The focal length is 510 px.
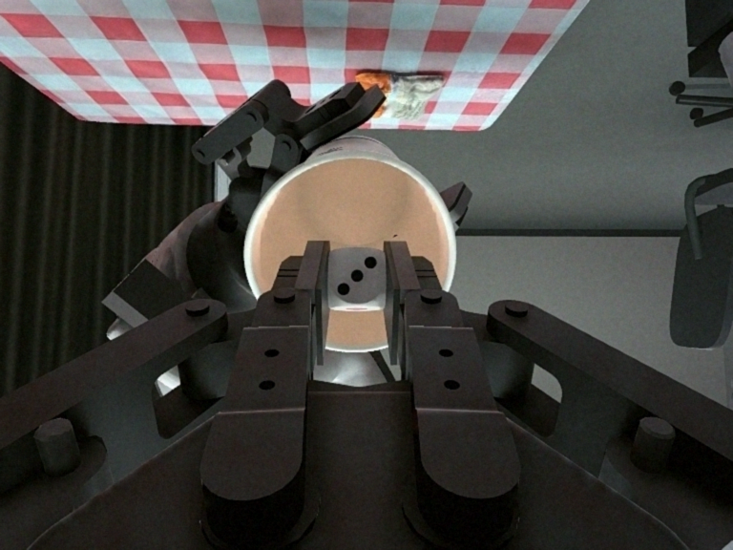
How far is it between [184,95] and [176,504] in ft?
2.184

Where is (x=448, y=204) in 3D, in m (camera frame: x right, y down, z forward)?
(0.035, -0.030, 0.221)

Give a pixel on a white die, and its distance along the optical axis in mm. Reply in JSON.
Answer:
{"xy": [345, 286], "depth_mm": 147}

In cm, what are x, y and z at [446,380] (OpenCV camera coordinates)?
(1.3, 1.7, 8.1)

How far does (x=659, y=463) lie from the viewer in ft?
0.260

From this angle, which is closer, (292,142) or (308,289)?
(308,289)

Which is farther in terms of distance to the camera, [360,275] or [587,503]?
[360,275]

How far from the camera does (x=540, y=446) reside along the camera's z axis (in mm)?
76

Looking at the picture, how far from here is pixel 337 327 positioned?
0.193 meters

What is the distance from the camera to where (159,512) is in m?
0.064

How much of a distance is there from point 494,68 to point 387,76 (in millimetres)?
122

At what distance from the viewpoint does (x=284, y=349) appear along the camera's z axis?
0.289 ft

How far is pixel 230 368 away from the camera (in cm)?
11.2

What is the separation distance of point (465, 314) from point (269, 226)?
0.095 meters

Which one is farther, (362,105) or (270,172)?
(270,172)

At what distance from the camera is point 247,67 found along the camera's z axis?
0.574m

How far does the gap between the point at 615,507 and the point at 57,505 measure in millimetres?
77

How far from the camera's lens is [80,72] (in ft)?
1.920
